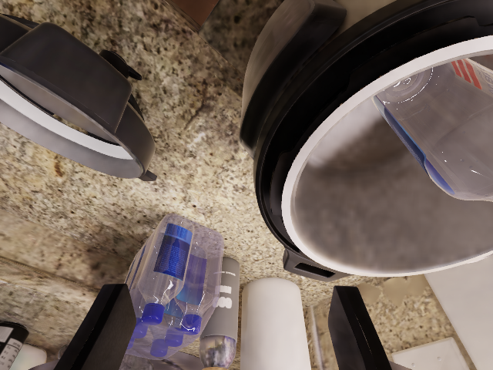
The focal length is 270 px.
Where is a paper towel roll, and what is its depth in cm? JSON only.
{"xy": [263, 319], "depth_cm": 57.5}
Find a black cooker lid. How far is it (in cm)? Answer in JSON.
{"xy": [92, 101], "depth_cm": 21.3}
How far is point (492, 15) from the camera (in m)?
0.13
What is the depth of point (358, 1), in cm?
16.2
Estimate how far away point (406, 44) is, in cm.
12.9
